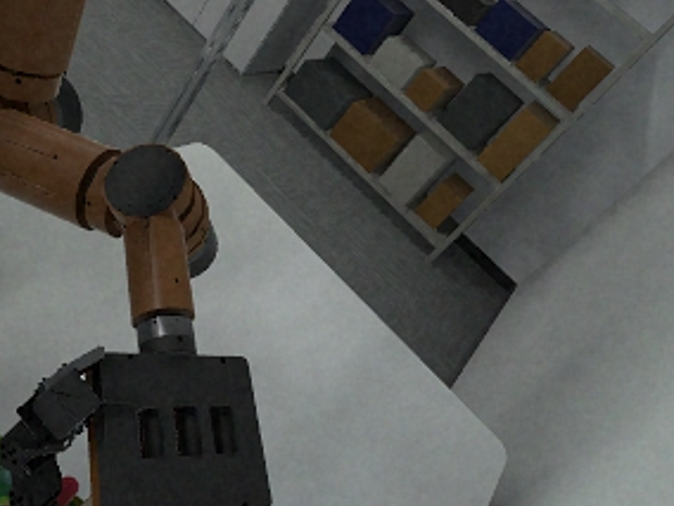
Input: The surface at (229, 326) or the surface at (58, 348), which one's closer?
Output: It's the surface at (58, 348).
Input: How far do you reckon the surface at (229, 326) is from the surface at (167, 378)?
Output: approx 53.3cm
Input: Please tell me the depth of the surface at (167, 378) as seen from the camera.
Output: It's roughly 49.8cm from the lens.
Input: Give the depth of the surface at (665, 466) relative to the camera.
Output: It's 91.6cm away.
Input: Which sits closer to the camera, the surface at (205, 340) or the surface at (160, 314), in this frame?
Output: The surface at (160, 314) is nearer the lens.
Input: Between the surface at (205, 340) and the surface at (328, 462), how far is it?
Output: Roughly 24.2cm in a straight line.
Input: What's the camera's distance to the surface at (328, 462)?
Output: Roughly 96.7cm.
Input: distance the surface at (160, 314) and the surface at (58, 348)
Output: I'd say 35.9cm.
